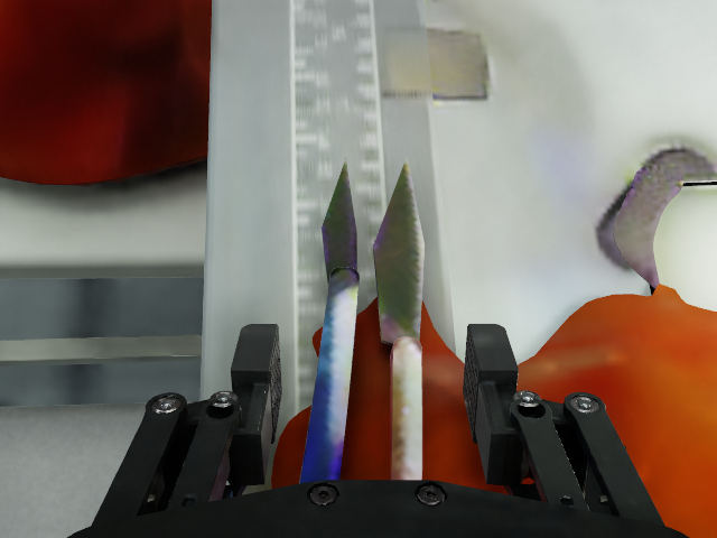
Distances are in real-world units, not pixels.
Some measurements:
Euclidean the spot at (x=456, y=272)–the spot at (x=678, y=61): 9.3 centimeters.
Euclidean the spot at (x=332, y=191)–the spot at (x=584, y=266): 6.8 centimeters.
Euclidean the spot at (x=627, y=479)–the spot at (x=201, y=288): 89.6 centimeters.
distance camera to the spot at (x=456, y=272): 19.9 centimeters.
